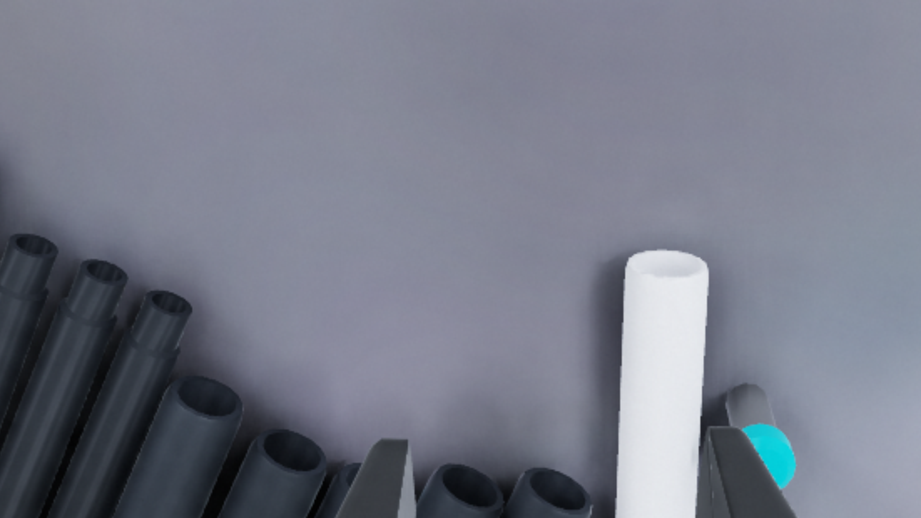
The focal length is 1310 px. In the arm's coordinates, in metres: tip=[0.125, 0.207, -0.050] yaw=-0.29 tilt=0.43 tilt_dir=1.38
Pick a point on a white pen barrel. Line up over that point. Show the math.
White pen barrel: at (644, 433)
Where the gripper would land: (561, 325)
Offset right in the image ≈ 0.010 m
Offset up in the image ≈ -0.009 m
Image right, in the arm's axes = (cos(yaw), sin(yaw)) = (cos(-0.29), sin(-0.29)) = (0.958, -0.286)
Image up, in the arm's axes = (-sin(yaw), cos(yaw)) = (0.286, 0.958)
Move = offset right * image right + offset up * image up = 0.010 * (0.958, -0.286) + (-0.009) * (0.286, 0.958) = (0.007, -0.011) m
Target = tip + move = (0.125, 0.207) + (0.007, -0.011) = (0.132, 0.196) m
Length of the move = sqrt(0.007^2 + (-0.011)^2) = 0.013 m
Lined up before the move (within 0.02 m)? 0.013 < 0.02, so yes
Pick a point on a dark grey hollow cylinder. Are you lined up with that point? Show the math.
Dark grey hollow cylinder: at (174, 443)
Where the gripper would land: (561, 325)
Offset right in the image ≈ -0.045 m
Offset up in the image ≈ -0.011 m
Image right, in the arm's axes = (cos(yaw), sin(yaw)) = (cos(-0.29), sin(-0.29)) = (0.958, -0.286)
Image up, in the arm's axes = (-sin(yaw), cos(yaw)) = (0.286, 0.958)
Move = offset right * image right + offset up * image up = -0.045 * (0.958, -0.286) + (-0.011) * (0.286, 0.958) = (-0.046, 0.002) m
Target = tip + move = (0.125, 0.207) + (-0.046, 0.002) = (0.079, 0.209) m
Length of the move = sqrt((-0.046)^2 + 0.002^2) = 0.046 m
Lined up (within 0.02 m)? 0.046 >= 0.02, so no
